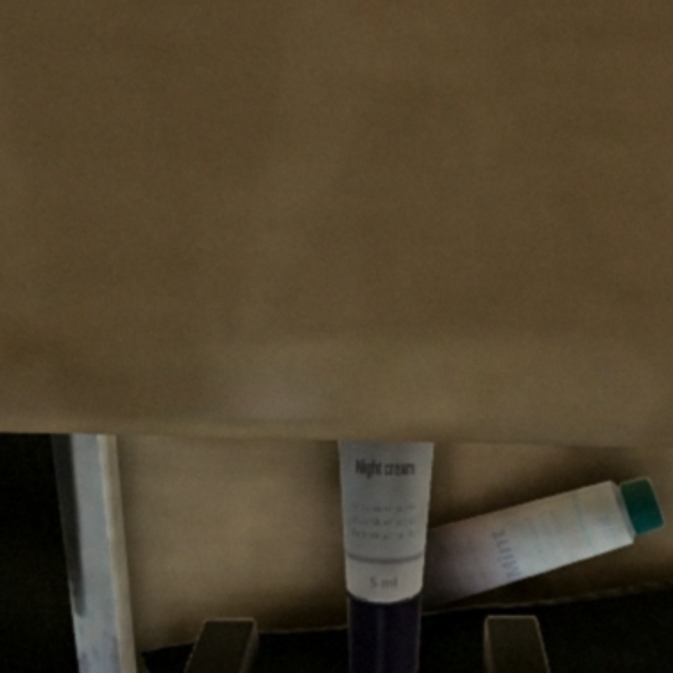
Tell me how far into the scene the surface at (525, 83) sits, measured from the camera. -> 7.5 cm, roughly.
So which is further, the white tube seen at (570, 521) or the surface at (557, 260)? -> the white tube seen at (570, 521)
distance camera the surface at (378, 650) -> The depth is 15.7 cm.
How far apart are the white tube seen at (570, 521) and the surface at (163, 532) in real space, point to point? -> Around 10.1 cm.
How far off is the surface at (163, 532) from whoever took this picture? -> Roughly 18.5 cm.
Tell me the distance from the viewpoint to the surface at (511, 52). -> Approximately 7.4 cm.
